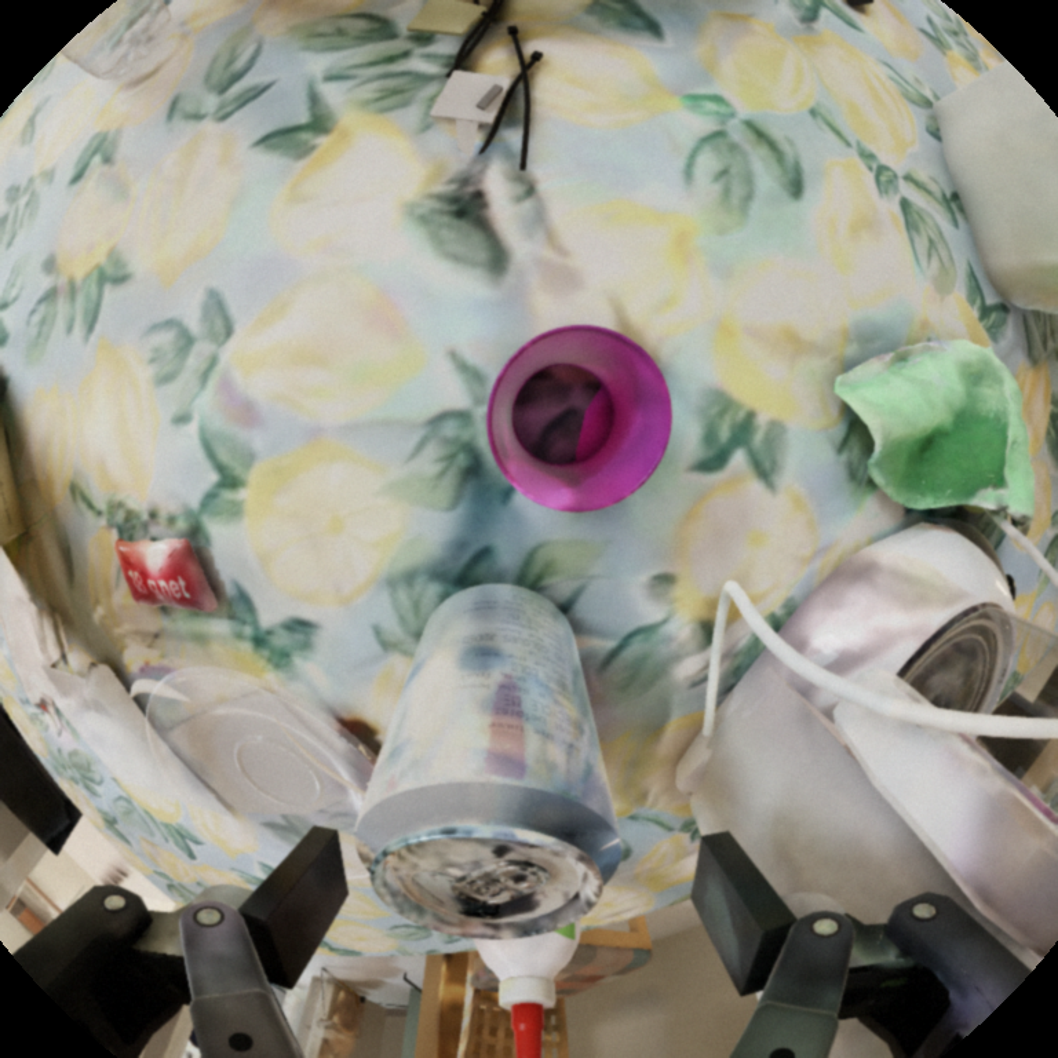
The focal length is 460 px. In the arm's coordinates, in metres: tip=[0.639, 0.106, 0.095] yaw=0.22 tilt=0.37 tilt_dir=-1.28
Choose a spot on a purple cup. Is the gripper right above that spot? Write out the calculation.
Purple cup: pixel (627, 393)
Spot straight below the gripper: (516, 662)
Error right in the image ≈ 0.038 m
Error up in the image ≈ 0.110 m
Image right, in the arm's axes = (cos(yaw), sin(yaw)) = (cos(0.22), sin(0.22)) = (0.976, 0.218)
Image up, in the arm's axes = (-sin(yaw), cos(yaw)) = (-0.218, 0.976)
Move = error right × image right + error up × image up = 0.038 × (0.976, 0.218) + 0.110 × (-0.218, 0.976) = (0.013, 0.116) m
New position = tip + move = (0.639, 0.106) + (0.013, 0.116) = (0.652, 0.222) m
Distance to move = √(0.013² + 0.116²) = 0.117 m
Lined up (within 0.02 m)? 0.117 ≥ 0.02, so no
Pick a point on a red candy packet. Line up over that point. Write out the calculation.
Red candy packet: pixel (159, 565)
Spot straight below the gripper: (516, 662)
Error right in the image ≈ -0.173 m
Error up in the image ≈ 0.044 m
Image right, in the arm's axes = (cos(yaw), sin(yaw)) = (cos(0.22), sin(0.22)) = (0.976, 0.218)
Image up, in the arm's axes = (-sin(yaw), cos(yaw)) = (-0.218, 0.976)
Move = error right × image right + error up × image up = -0.173 × (0.976, 0.218) + 0.044 × (-0.218, 0.976) = (-0.178, 0.005) m
New position = tip + move = (0.639, 0.106) + (-0.178, 0.005) = (0.461, 0.111) m
Distance to move = √((-0.178)² + 0.005²) = 0.178 m
Lined up to begin with (within 0.02 m)? 0.178 ≥ 0.02, so no
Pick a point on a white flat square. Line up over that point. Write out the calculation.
White flat square: pixel (471, 99)
Spot straight below the gripper: (516, 662)
Error right in the image ≈ -0.018 m
Error up in the image ≈ 0.241 m
Image right, in the arm's axes = (cos(yaw), sin(yaw)) = (cos(0.22), sin(0.22)) = (0.976, 0.218)
Image up, in the arm's axes = (-sin(yaw), cos(yaw)) = (-0.218, 0.976)
Move = error right × image right + error up × image up = -0.018 × (0.976, 0.218) + 0.241 × (-0.218, 0.976) = (-0.070, 0.231) m
New position = tip + move = (0.639, 0.106) + (-0.070, 0.231) = (0.569, 0.337) m
Distance to move = √((-0.070)² + 0.231²) = 0.241 m
Lined up to begin with (within 0.02 m)? 0.241 ≥ 0.02, so no
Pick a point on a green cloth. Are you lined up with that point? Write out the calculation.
Green cloth: pixel (938, 409)
Spot straight below the gripper: (516, 662)
Error right in the image ≈ 0.190 m
Error up in the image ≈ 0.119 m
Image right, in the arm's axes = (cos(yaw), sin(yaw)) = (cos(0.22), sin(0.22)) = (0.976, 0.218)
Image up, in the arm's axes = (-sin(yaw), cos(yaw)) = (-0.218, 0.976)
Move = error right × image right + error up × image up = 0.190 × (0.976, 0.218) + 0.119 × (-0.218, 0.976) = (0.159, 0.158) m
New position = tip + move = (0.639, 0.106) + (0.159, 0.158) = (0.798, 0.264) m
Distance to move = √(0.159² + 0.158²) = 0.224 m
Lined up (within 0.02 m)? 0.224 ≥ 0.02, so no
